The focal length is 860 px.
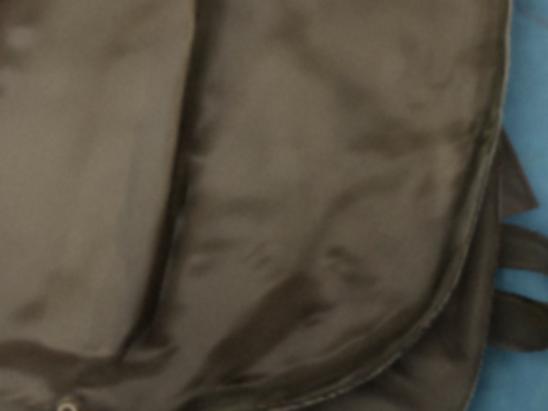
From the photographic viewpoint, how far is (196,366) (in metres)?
0.379

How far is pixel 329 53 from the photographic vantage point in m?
0.385

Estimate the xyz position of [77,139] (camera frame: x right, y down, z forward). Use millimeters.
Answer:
(-86, -29, 387)

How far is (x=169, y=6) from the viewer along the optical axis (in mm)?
378

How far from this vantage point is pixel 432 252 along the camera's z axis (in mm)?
384

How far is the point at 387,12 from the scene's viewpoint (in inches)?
15.13

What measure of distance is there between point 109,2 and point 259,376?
178mm

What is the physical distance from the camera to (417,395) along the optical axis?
1.322ft

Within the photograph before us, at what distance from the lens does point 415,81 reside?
38.5 cm

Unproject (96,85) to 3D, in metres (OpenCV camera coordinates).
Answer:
(-0.078, -0.053, 0.386)

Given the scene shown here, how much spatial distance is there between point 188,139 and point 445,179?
117mm

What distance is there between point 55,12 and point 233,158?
10.3 cm

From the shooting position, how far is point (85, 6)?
38.9 cm

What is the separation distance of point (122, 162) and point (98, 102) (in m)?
0.029

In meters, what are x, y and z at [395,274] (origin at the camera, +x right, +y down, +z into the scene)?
(0.054, 0.031, 0.385)

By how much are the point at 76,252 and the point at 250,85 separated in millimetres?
106

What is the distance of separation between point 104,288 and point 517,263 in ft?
0.636

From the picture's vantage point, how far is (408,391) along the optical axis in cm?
40.3
